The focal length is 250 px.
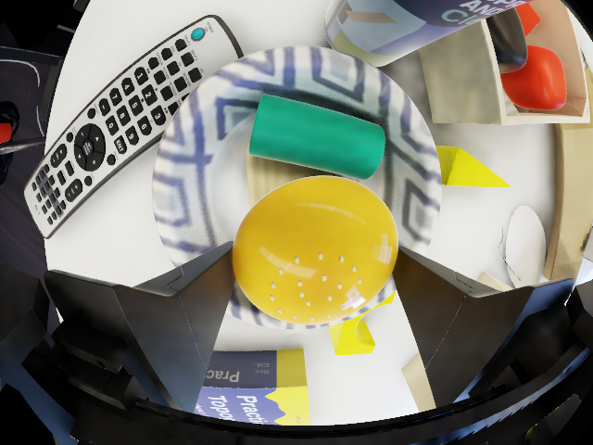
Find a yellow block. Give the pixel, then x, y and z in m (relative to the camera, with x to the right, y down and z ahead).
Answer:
(456, 166), at (0.090, -0.032, 0.116)

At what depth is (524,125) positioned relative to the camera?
13.3cm

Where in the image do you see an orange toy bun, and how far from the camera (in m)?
(305, 244), 0.083 m

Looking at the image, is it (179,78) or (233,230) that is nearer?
(179,78)

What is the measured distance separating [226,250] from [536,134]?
0.265 meters

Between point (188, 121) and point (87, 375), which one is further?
point (188, 121)

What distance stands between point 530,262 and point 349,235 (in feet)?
0.839

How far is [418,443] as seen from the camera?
0.023m

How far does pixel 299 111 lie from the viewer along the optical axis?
0.323ft

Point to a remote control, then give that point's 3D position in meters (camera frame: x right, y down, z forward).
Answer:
(98, 144), at (-0.115, -0.046, 0.105)

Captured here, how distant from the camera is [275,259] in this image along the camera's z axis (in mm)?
85

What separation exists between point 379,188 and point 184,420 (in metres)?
0.145

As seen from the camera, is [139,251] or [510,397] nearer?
[510,397]

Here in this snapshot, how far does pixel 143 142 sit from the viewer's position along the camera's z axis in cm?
10.9

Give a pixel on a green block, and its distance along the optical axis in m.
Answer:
(301, 123), 0.098 m

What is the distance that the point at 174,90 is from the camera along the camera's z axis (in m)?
0.102

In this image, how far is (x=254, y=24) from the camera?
10.9cm

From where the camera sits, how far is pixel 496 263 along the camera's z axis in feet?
0.590

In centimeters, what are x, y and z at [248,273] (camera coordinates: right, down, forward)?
(-1.8, 2.0, 9.1)

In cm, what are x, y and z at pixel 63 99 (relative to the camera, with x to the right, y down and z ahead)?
(-17.6, -9.3, 10.8)
